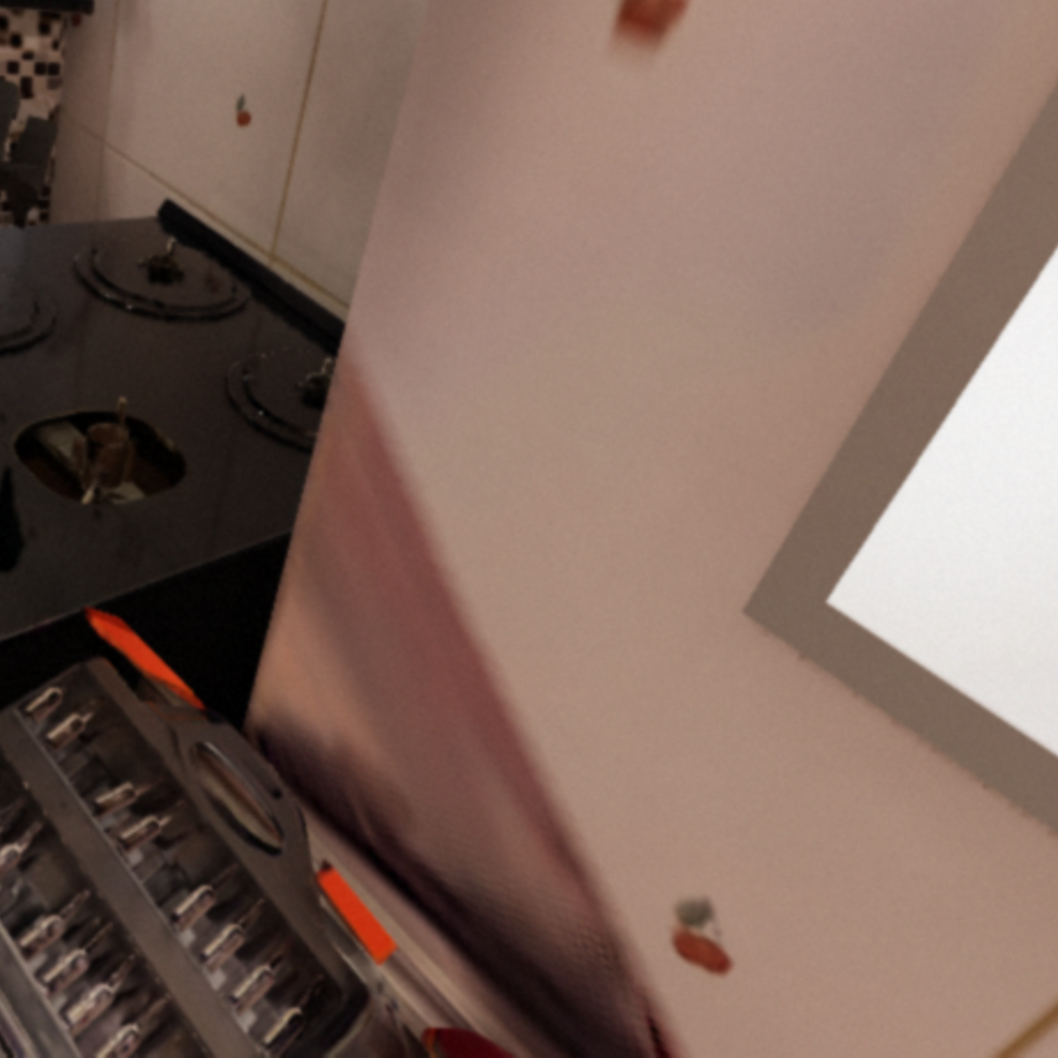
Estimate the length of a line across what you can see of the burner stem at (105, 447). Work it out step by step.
True size ≈ 4.7 cm
Edge pixels: (92, 425), (126, 482)
Size in the image = √((126 − 92)² + (482 − 425)²) = 66 px
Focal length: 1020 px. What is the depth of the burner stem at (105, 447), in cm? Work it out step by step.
Depth = focal length × true size ÷ size in the image = 1020 × 4.7 ÷ 66 = 72.6 cm
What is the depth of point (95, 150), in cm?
131.1
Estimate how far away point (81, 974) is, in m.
0.45
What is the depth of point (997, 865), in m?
0.30
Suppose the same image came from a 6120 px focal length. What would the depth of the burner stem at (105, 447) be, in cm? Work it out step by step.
Depth = focal length × true size ÷ size in the image = 6120 × 4.7 ÷ 66 = 435.8 cm
